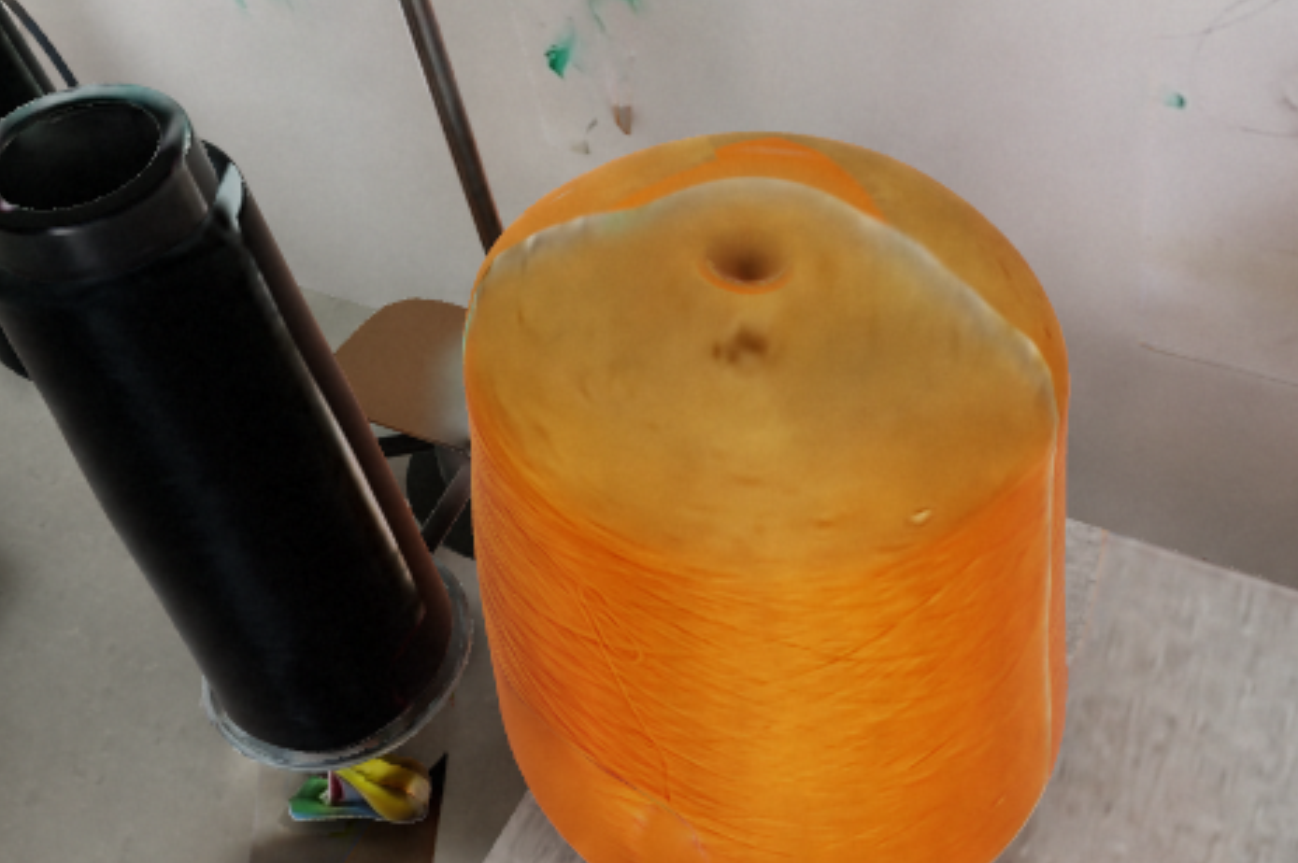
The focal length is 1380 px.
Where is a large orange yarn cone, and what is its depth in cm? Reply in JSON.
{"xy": [842, 578], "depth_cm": 26.0}
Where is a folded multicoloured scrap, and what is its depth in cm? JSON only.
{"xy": [354, 797], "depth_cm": 40.5}
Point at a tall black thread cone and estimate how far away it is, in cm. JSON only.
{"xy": [306, 589], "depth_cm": 35.0}
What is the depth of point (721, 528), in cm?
25.7
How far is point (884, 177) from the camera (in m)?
0.305
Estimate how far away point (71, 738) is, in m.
0.451
